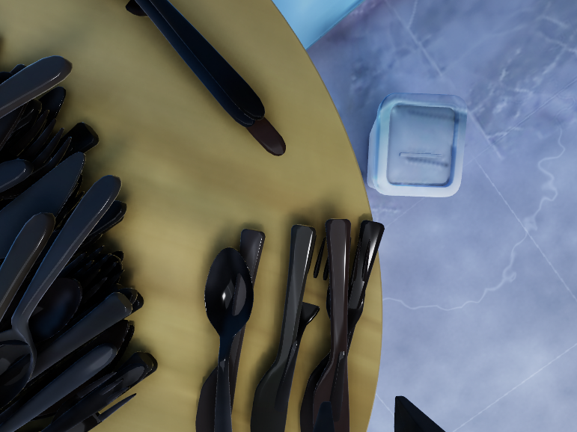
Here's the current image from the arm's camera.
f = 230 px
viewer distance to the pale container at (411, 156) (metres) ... 0.567
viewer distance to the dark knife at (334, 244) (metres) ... 0.122
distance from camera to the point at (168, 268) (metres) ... 0.146
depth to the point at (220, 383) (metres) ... 0.133
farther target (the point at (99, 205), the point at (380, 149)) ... point at (380, 149)
